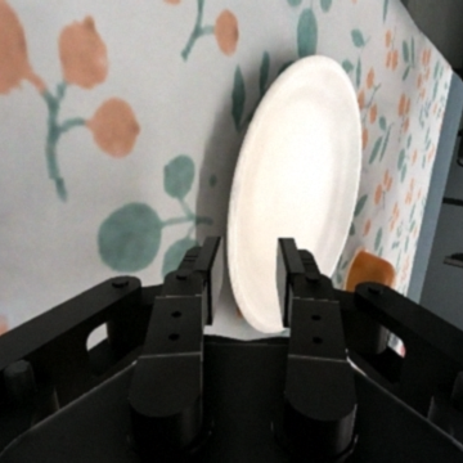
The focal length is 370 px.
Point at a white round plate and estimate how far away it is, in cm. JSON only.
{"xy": [317, 180], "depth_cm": 31.6}
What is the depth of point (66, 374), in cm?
9.3
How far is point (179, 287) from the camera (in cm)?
11.2
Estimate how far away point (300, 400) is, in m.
0.06
